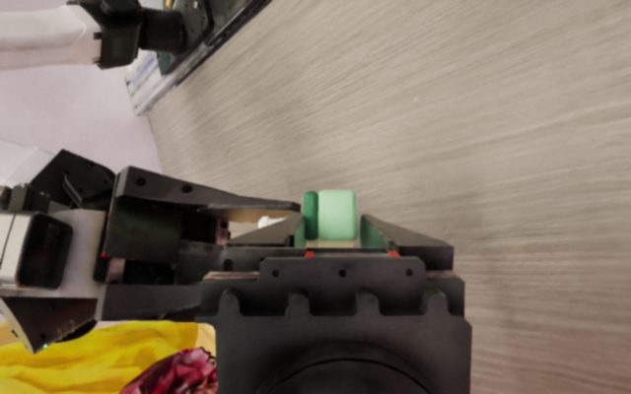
From the lens, point (295, 161) is about 464 mm away.
Comparing how far point (38, 244) and point (356, 371) are from the camera, the nearer is point (356, 371).
Looking at point (426, 241) and point (608, 53), the camera sits closer to point (426, 241).
